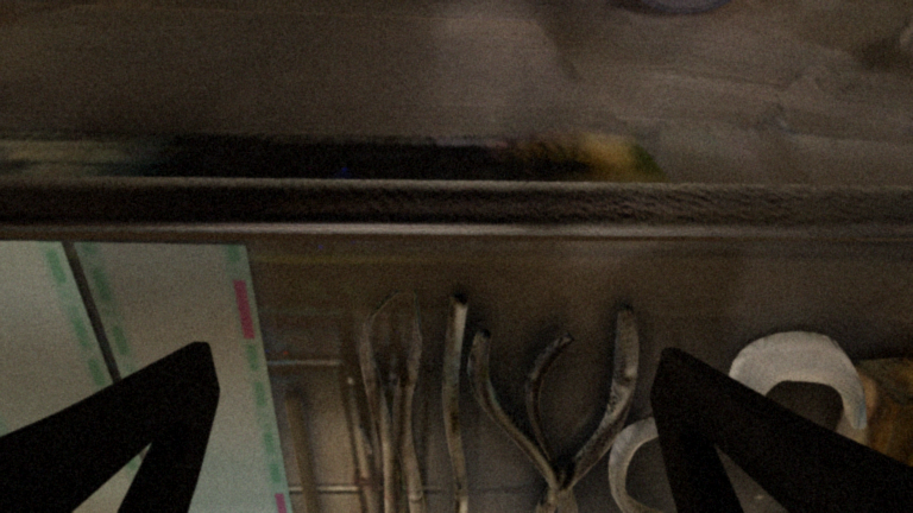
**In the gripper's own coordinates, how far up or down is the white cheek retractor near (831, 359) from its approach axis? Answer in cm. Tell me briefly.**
The gripper should go 4.4 cm down.

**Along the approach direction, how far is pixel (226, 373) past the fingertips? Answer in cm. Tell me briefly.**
About 6.1 cm.

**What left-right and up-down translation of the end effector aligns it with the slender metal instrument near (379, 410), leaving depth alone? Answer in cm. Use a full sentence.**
The offset is 2.2 cm to the left and 7.0 cm down.

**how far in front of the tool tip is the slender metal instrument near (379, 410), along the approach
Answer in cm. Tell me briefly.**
5.8 cm from the fingertips.

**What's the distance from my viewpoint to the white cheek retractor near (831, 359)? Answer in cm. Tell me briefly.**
18.6 cm, roughly.

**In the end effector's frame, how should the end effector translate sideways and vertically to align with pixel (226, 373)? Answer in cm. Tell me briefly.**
Go 7.3 cm to the left and 5.5 cm down.

